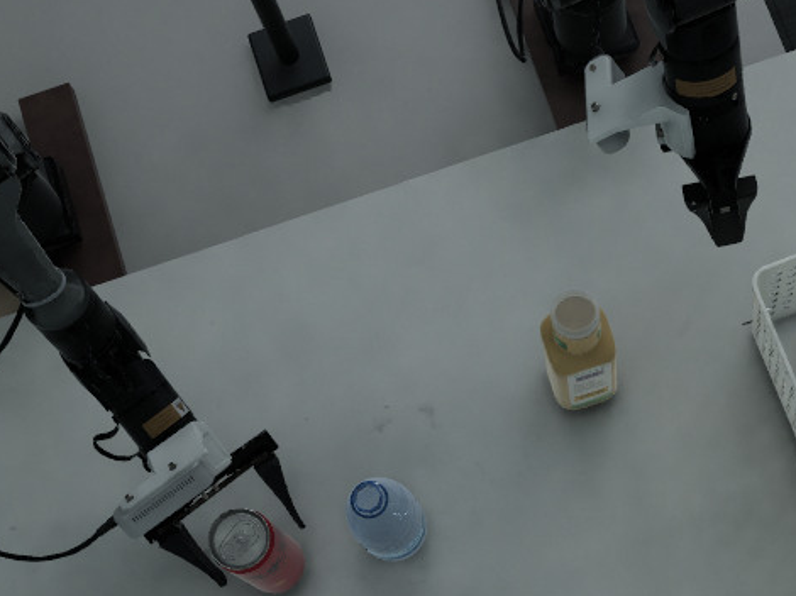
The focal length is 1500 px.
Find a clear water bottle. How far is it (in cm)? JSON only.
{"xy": [376, 510], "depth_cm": 127.8}
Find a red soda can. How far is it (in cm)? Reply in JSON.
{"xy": [266, 557], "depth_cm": 128.7}
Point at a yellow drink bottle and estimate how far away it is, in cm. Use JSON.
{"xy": [588, 371], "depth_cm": 131.9}
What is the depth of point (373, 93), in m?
1.569
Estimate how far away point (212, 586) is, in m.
1.428
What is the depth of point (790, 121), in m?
1.484
